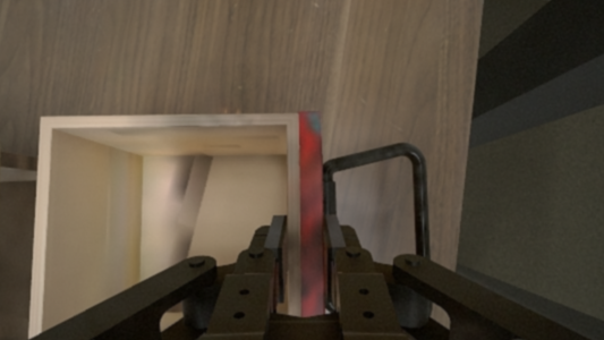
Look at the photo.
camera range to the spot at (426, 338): 10.2 cm
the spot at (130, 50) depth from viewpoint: 28.5 cm
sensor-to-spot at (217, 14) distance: 28.7 cm
